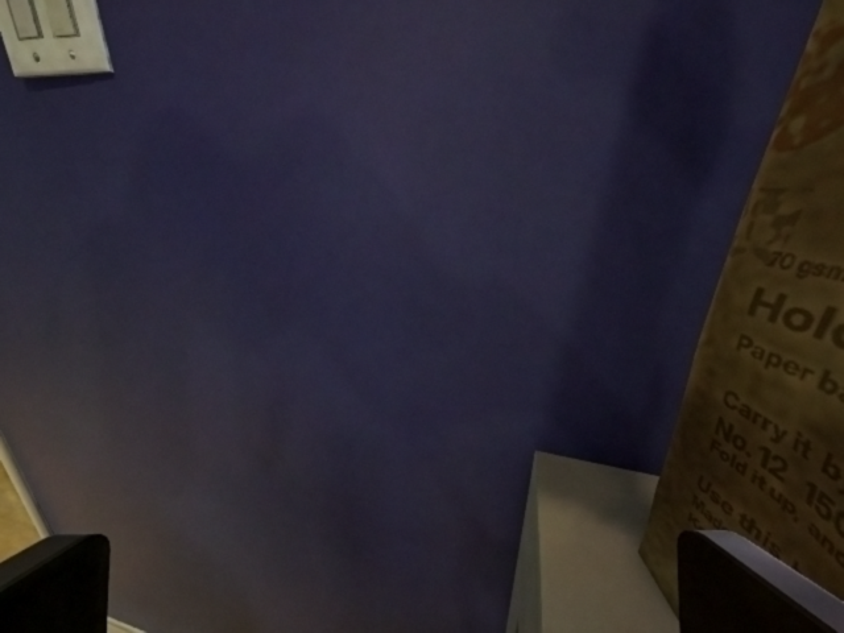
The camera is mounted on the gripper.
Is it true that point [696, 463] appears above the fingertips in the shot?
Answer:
yep
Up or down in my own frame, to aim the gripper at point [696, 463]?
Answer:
down
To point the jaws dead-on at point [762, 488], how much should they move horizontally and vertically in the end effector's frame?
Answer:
0.171 meters to the right, then 0.037 meters down
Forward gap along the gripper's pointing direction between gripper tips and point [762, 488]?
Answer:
0.106 meters
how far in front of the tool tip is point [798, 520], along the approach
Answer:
0.091 meters
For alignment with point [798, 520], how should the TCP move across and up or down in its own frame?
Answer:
0.171 meters to the right, then 0.044 meters down
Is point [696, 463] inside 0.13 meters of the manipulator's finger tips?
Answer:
nope
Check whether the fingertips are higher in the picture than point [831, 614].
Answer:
yep
